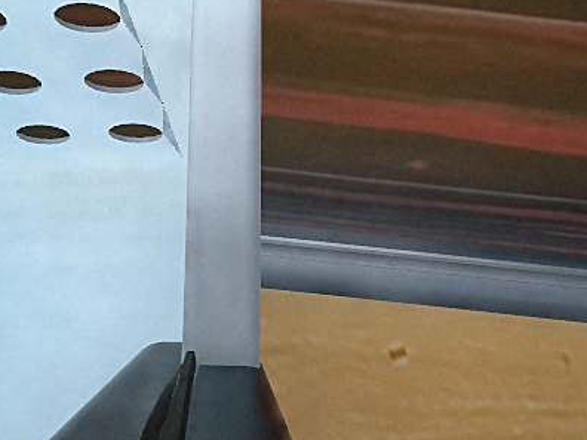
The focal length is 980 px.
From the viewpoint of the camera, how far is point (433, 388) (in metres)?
0.411

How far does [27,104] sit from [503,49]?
221mm

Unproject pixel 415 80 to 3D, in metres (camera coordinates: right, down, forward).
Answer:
(0.043, -0.049, 0.349)

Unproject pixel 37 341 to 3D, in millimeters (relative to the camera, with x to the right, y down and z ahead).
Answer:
(-43, 20, 164)

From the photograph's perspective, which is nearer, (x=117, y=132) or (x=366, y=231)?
(x=117, y=132)

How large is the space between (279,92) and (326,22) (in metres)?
0.044

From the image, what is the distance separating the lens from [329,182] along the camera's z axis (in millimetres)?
419

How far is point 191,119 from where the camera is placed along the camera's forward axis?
0.280ft

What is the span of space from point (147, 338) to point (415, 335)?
27.3 centimetres

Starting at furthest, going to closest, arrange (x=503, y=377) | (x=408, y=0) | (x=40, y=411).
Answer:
(x=503, y=377) → (x=408, y=0) → (x=40, y=411)

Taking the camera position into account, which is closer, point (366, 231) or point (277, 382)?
point (277, 382)

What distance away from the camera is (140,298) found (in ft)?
0.542

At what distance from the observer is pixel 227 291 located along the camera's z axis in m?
0.080

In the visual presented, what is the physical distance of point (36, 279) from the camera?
0.167 m

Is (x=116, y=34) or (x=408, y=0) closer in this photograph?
(x=116, y=34)

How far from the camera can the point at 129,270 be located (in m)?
0.167

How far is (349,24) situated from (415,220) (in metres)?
0.144

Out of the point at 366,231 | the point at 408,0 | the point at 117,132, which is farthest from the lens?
the point at 366,231

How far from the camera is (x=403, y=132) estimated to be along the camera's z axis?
0.380m

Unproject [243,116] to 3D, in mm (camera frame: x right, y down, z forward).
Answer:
(-4, -9, 85)

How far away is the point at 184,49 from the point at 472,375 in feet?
1.039

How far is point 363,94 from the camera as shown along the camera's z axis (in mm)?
358

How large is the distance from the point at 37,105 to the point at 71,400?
0.161ft
